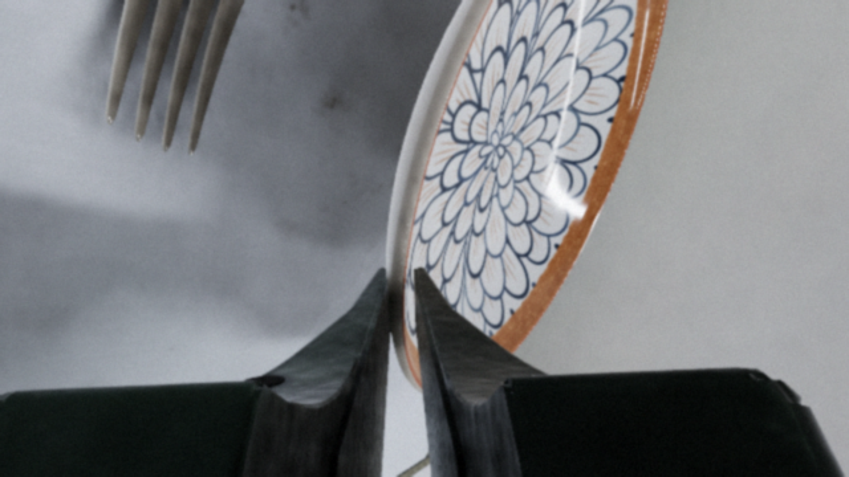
1. Left/right offset of the silver utensil near (x=223, y=21) with respect to the end effector?
left 42 millimetres
2. Along the approach vector, what's the offset from the TCP to the silver utensil near (x=223, y=21)?
roughly 42 millimetres
